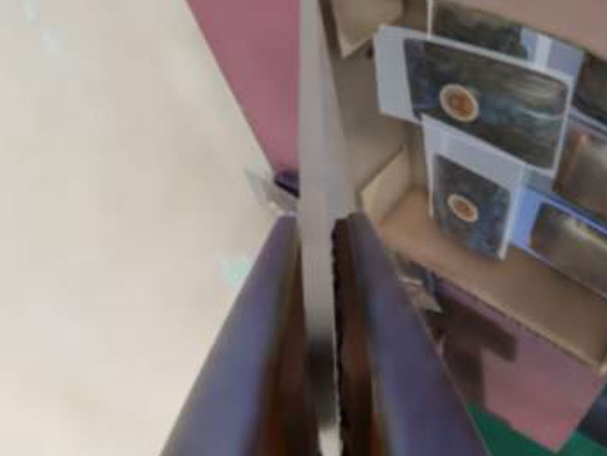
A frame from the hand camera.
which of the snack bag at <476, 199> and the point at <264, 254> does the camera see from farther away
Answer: The snack bag at <476, 199>
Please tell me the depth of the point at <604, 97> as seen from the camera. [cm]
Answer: Approximately 25.2 cm
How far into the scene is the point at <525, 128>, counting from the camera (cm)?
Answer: Approximately 29.6 cm
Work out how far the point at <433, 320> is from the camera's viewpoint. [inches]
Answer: Approximately 31.6 in
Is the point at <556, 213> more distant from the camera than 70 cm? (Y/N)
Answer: N
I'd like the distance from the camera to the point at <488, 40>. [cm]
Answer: Approximately 29.6 cm
